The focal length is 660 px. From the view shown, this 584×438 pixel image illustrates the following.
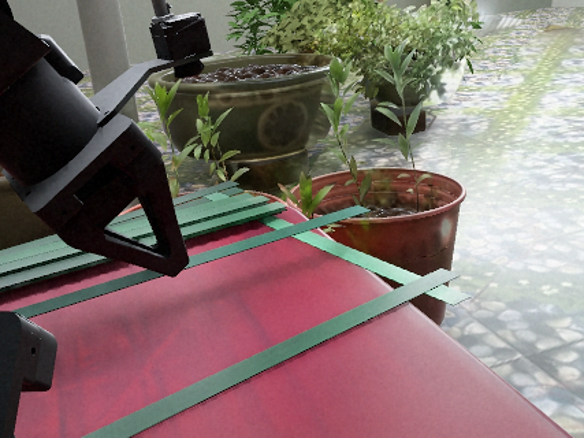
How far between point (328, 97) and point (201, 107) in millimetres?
1214

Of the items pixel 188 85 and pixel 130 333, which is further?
pixel 188 85

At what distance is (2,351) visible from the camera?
190 millimetres

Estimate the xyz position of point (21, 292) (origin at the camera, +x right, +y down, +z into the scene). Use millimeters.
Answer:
(-187, 50, 452)

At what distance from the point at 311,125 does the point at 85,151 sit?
76.18 inches

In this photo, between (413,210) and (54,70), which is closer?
(54,70)

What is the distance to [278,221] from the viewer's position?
1.756 ft

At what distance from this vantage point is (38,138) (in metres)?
0.32

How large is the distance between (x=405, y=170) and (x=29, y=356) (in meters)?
1.27

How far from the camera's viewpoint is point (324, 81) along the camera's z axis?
2.24m

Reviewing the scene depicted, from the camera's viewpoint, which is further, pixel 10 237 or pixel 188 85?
pixel 188 85

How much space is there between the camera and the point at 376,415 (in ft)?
0.98

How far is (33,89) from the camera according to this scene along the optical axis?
0.31m

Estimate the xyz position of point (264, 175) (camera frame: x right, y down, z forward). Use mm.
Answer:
(-91, -144, 2200)

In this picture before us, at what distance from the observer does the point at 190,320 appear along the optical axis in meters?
0.40

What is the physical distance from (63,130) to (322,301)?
18.0 cm

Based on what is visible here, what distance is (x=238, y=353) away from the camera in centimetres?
35.7
